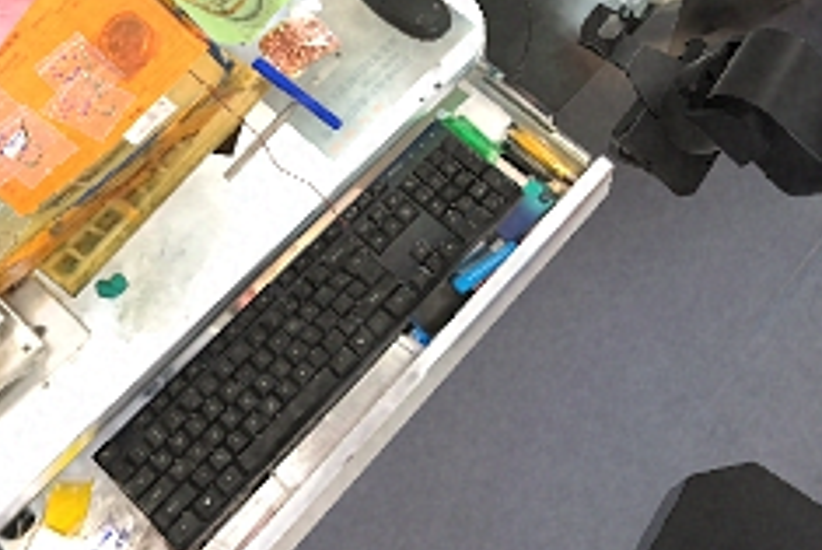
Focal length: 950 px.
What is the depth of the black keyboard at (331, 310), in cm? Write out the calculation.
Actual size: about 43.4 cm
Opposite edges: (136, 507), (485, 157)
Size in pixels = sqrt((485 - 136)^2 + (507 - 157)^2) = 494 px
Depth = focal length * actual size / size in pixels = 950 * 43.4 / 494 = 83.5 cm
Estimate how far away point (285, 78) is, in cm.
90.8
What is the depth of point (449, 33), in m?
0.949
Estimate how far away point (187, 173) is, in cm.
87.4
